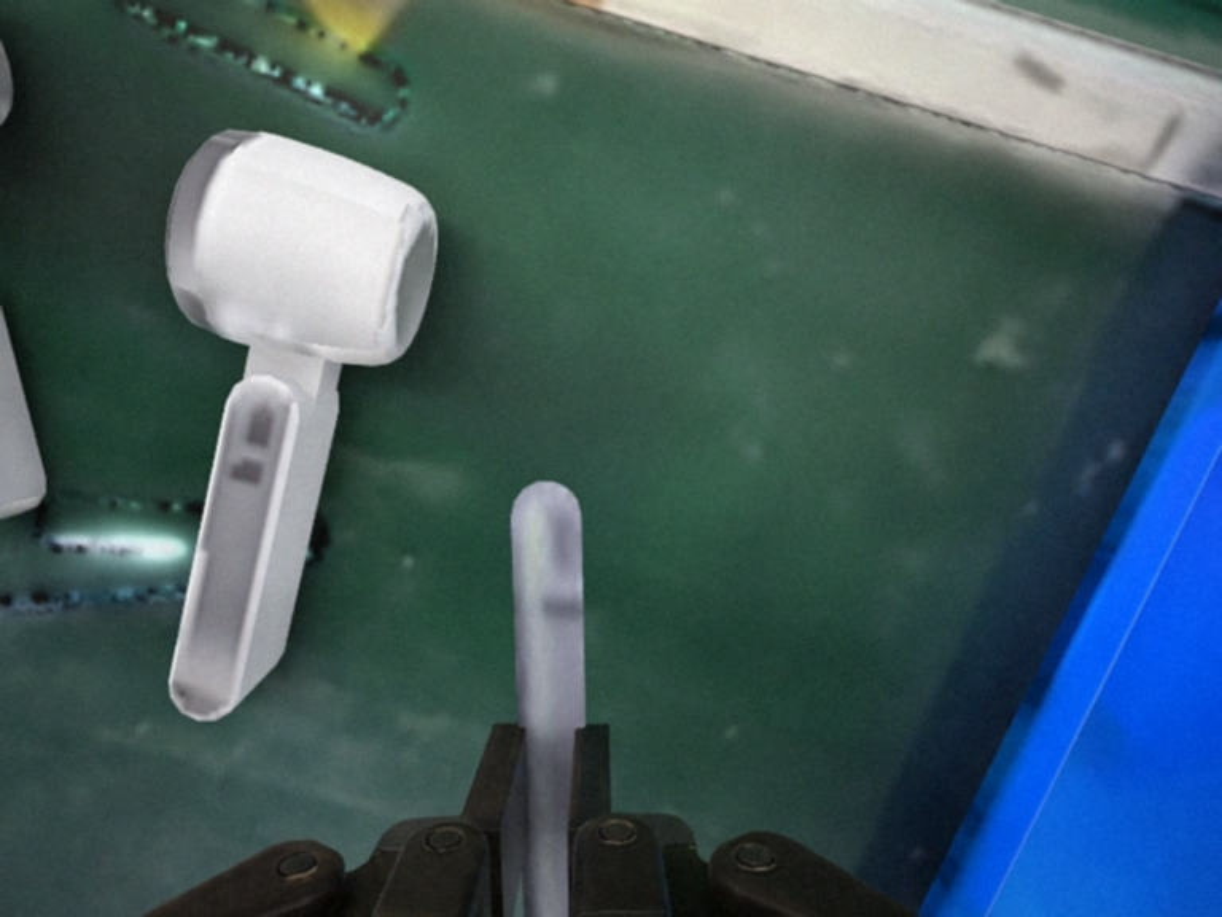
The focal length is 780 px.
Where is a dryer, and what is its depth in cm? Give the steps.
Pixel: (361, 260)
Opposite edges: (183, 713), (324, 150)
Apparent span = sqrt((324 - 183)**2 + (713 - 150)**2) = 580 px
True span ~ 16.6 cm
Distance = focal length * true span / apparent span = 780 * 16.6 / 580 = 22.3 cm
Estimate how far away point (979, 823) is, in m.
0.233
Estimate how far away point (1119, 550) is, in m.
0.226
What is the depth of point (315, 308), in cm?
20.8
